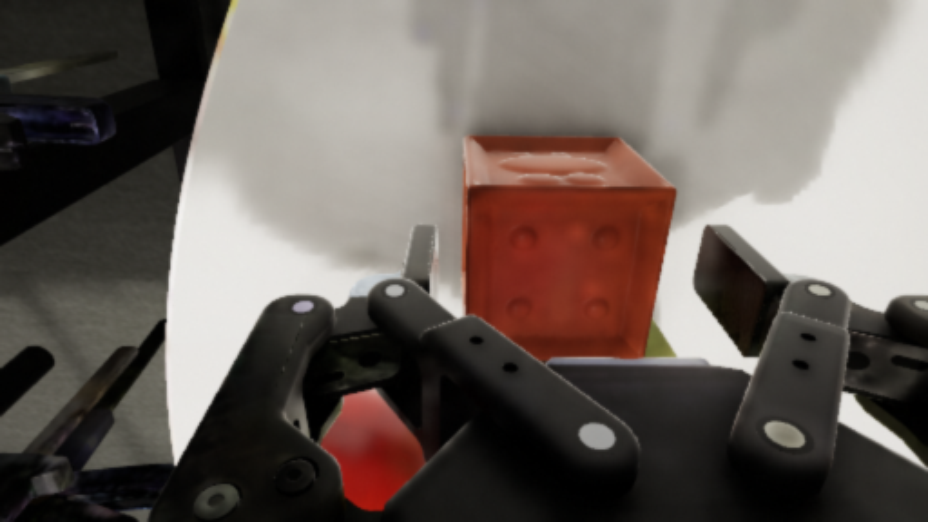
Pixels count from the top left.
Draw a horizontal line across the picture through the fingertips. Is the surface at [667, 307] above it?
no
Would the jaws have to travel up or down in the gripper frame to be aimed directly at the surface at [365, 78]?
up
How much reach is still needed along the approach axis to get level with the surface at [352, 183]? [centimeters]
3
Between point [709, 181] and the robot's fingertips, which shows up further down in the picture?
the robot's fingertips
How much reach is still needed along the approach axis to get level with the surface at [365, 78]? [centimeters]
3
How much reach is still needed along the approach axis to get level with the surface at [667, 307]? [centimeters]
3
